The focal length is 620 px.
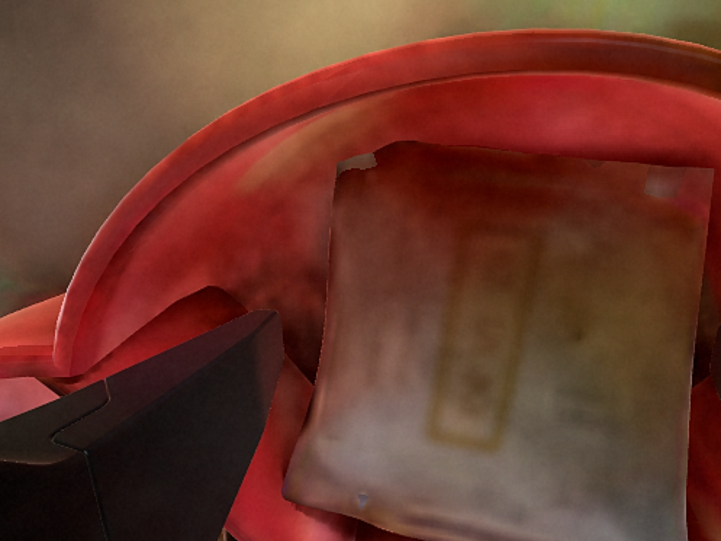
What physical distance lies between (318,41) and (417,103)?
2.4 cm

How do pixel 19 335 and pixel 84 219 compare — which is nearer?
pixel 19 335

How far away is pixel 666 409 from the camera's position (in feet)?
0.339

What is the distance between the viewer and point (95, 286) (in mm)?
89

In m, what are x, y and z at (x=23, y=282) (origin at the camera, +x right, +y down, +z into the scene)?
(-0.076, 0.002, 0.159)

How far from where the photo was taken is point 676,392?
103 millimetres

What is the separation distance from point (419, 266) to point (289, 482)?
48 millimetres

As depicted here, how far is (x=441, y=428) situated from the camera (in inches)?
4.30

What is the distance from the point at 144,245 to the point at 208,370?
0.064 feet

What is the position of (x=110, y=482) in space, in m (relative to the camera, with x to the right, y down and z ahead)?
(-0.025, 0.022, 0.070)

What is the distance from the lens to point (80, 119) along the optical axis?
0.137 meters

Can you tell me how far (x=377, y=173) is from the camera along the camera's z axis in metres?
0.119

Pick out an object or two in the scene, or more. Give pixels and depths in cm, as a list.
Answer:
- snack packet (533, 309): 10.6 cm

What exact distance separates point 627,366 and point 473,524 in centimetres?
4.0

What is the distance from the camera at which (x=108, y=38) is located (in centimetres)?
12.8

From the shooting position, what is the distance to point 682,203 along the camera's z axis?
0.345 ft
